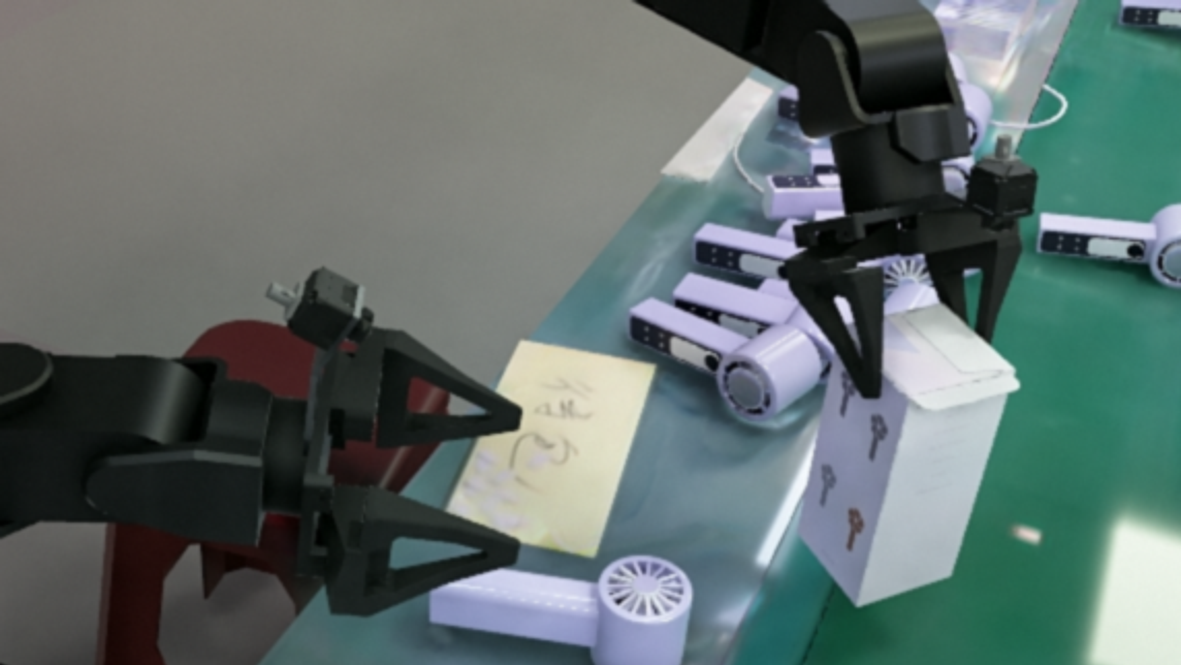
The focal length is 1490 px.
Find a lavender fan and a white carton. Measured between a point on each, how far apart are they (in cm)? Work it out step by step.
Lavender fan: at (657, 593), depth ≈ 87.4 cm
White carton: at (899, 455), depth ≈ 82.1 cm
Difference across the image ≈ 15.7 cm
Depth difference = 87.4 - 82.1 = 5.3 cm
Straight-line distance = √(difference across the image² + depth difference²) = √(15.7² + 5.3²) = 16.6 cm
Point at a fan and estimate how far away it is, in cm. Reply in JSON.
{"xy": [785, 370], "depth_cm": 108.5}
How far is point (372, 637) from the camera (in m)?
0.905
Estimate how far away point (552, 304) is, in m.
2.530
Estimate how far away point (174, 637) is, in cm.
186.3
